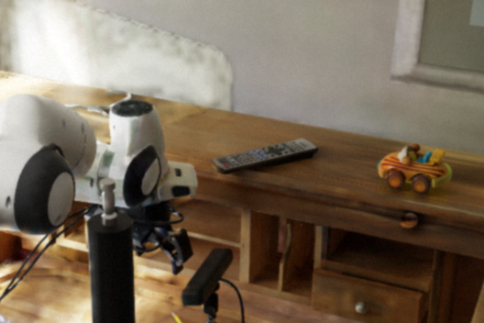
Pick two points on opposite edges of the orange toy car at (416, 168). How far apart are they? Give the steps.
True size: about 10.3 cm
Opposite edges: (386, 183), (443, 156)
Apparent size = sqrt((443 - 386)^2 + (183 - 156)^2) = 63 px
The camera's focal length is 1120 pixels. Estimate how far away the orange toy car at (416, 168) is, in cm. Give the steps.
Distance from the camera = focal length * true size / apparent size = 1120 * 10.3 / 63 = 183.1 cm
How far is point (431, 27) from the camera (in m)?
1.977
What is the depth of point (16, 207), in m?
1.358
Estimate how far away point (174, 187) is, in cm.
187.5
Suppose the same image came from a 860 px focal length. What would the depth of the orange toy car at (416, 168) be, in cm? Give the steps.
Distance from the camera = focal length * true size / apparent size = 860 * 10.3 / 63 = 140.6 cm
